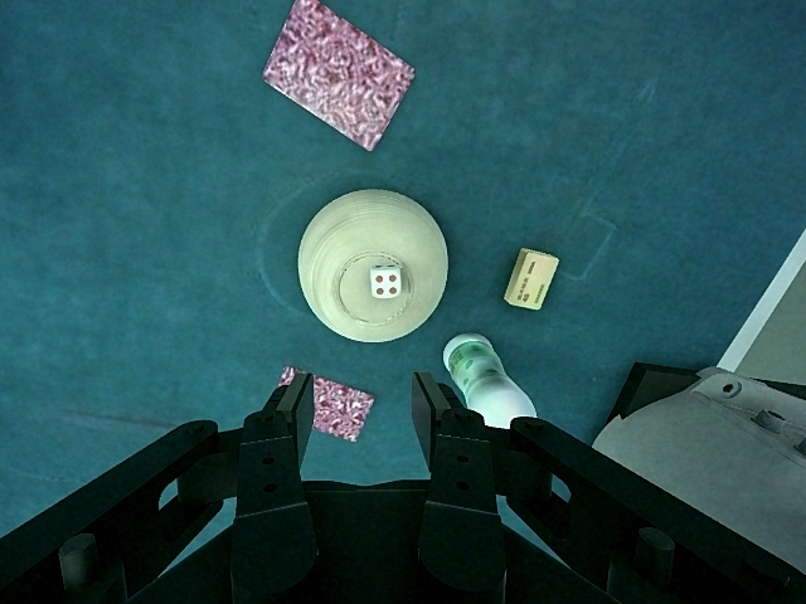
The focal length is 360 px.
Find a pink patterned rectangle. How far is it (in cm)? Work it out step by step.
Pixel: (349, 93)
Endpoints: (280, 34), (395, 110)
Apparent size = √((395 − 280)² + (110 − 34)²) = 138 px
True size ≈ 8.6 cm
Depth = focal length × true size / apparent size = 360 × 8.6 / 138 = 22.4 cm
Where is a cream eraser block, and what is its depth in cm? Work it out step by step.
Pixel: (529, 290)
Endpoints: (521, 306), (540, 253)
Apparent size = √((540 − 521)² + (306 − 253)²) = 56 px
True size ≈ 4.3 cm
Depth = focal length × true size / apparent size = 360 × 4.3 / 56 = 27.6 cm
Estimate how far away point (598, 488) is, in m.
0.075
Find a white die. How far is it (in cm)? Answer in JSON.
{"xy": [385, 285], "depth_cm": 21.0}
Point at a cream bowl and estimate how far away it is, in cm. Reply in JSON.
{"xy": [397, 233], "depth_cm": 22.5}
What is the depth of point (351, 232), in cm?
22.5
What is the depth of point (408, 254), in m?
0.225
